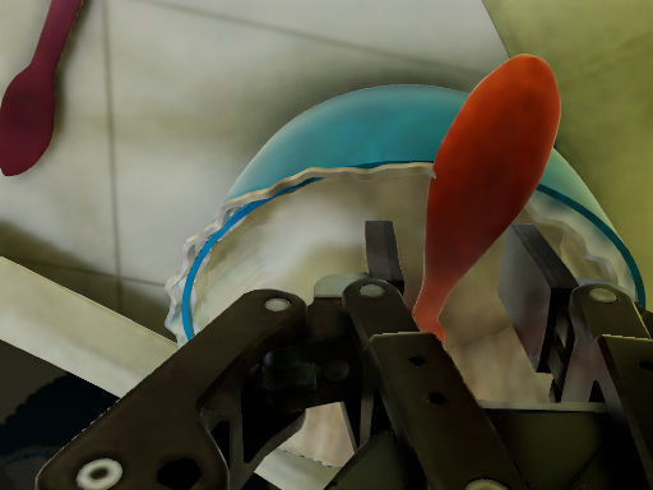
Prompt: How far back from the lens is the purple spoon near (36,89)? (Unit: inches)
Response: 7.1

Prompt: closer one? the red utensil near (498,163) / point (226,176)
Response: red utensil near (498,163)

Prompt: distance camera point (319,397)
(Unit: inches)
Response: 4.9

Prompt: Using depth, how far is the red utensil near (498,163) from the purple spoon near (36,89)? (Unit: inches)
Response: 5.1

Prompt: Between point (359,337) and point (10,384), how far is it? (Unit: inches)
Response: 4.6

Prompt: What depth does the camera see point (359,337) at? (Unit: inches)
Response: 4.4

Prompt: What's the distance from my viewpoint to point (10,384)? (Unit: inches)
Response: 7.0

